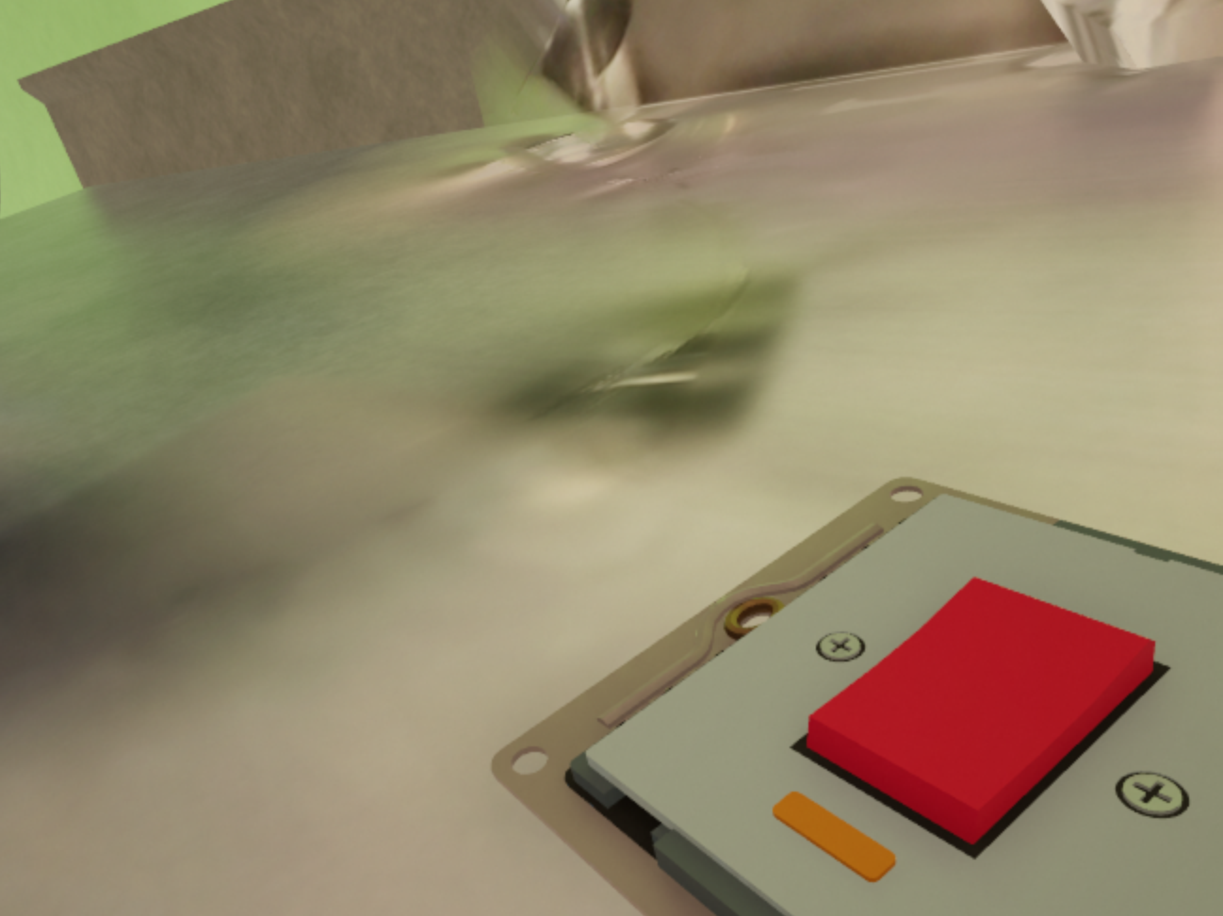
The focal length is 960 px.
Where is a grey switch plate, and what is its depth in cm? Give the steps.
Position in the image: (1009, 694)
Edge pixels: (919, 629), (1053, 768)
Apparent span = √((1053 - 919)² + (768 - 629)²) = 193 px
Physical span ≈ 2.1 cm
Depth = focal length × physical span / apparent span = 960 × 2.1 / 193 = 10.4 cm
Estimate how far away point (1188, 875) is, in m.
0.08
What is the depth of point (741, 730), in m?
0.11
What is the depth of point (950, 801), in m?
0.09
